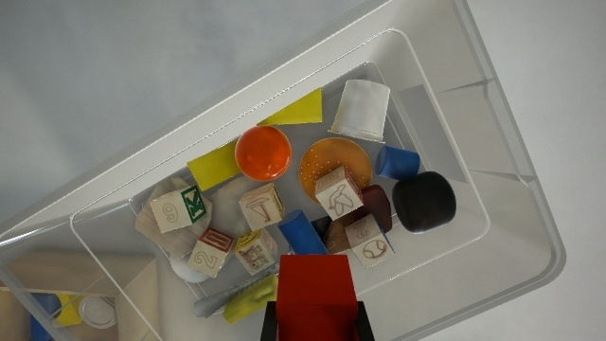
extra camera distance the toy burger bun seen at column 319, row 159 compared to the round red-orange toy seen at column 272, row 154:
3 cm
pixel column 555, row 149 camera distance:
27 cm
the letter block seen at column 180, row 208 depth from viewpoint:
23 cm
